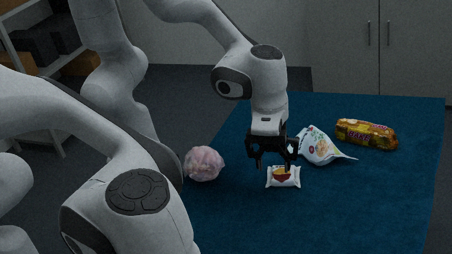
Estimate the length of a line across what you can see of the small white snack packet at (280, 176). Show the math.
True size ≈ 9.1 cm
Opposite edges: (267, 176), (299, 176)
Size in the image = 299 - 267 = 32 px
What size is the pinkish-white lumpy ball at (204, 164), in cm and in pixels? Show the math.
True size ≈ 11.2 cm
Opposite edges: (187, 152), (218, 174)
Size in the image = √((218 - 187)² + (174 - 152)²) = 38 px
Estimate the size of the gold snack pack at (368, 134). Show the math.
True size ≈ 18.1 cm
Opposite edges: (335, 126), (397, 141)
Size in the image = √((397 - 335)² + (141 - 126)²) = 64 px
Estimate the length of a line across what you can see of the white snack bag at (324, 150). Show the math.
True size ≈ 8.0 cm
Opposite edges: (314, 164), (331, 142)
Size in the image = √((331 - 314)² + (164 - 142)²) = 28 px
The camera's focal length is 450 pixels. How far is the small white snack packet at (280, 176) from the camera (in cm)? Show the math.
Depth = focal length · true size / size in the image = 450 · 9.1 / 32 = 128.0 cm
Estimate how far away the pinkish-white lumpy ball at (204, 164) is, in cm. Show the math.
Depth = focal length · true size / size in the image = 450 · 11.2 / 38 = 132.6 cm
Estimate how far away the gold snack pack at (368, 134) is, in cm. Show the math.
Depth = focal length · true size / size in the image = 450 · 18.1 / 64 = 127.3 cm
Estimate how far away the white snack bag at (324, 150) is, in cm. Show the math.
Depth = focal length · true size / size in the image = 450 · 8.0 / 28 = 128.6 cm
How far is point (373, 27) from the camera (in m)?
2.475
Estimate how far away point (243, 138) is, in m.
1.502
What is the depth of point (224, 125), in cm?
158.8
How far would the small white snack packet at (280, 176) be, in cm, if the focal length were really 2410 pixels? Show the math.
Depth = focal length · true size / size in the image = 2410 · 9.1 / 32 = 685.3 cm
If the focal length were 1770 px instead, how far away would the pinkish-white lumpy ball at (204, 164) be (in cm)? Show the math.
Depth = focal length · true size / size in the image = 1770 · 11.2 / 38 = 521.7 cm
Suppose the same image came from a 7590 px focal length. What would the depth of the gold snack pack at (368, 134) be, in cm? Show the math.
Depth = focal length · true size / size in the image = 7590 · 18.1 / 64 = 2146.5 cm
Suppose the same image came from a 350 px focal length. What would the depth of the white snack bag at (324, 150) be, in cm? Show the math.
Depth = focal length · true size / size in the image = 350 · 8.0 / 28 = 100.0 cm
